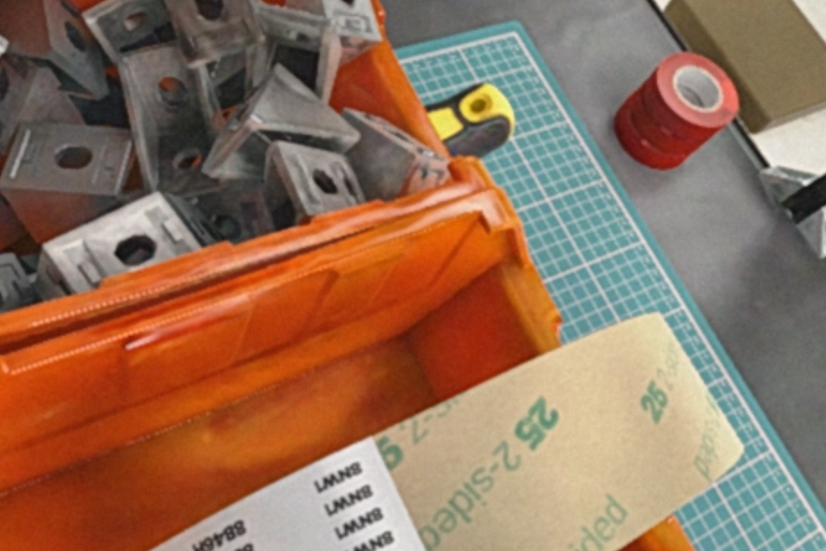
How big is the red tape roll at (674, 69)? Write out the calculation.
Actual span ≈ 5.8 cm
Opposite edges: (659, 65), (721, 128)
Span in the image = √((721 - 659)² + (128 - 65)²) = 88 px
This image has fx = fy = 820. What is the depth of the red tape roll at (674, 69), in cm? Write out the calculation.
Depth = focal length · actual span / span in the image = 820 · 5.8 / 88 = 54.0 cm
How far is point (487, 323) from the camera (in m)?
0.215
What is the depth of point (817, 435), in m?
0.518
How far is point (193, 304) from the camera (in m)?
0.144
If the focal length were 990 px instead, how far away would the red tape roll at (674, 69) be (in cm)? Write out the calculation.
Depth = focal length · actual span / span in the image = 990 · 5.8 / 88 = 65.2 cm
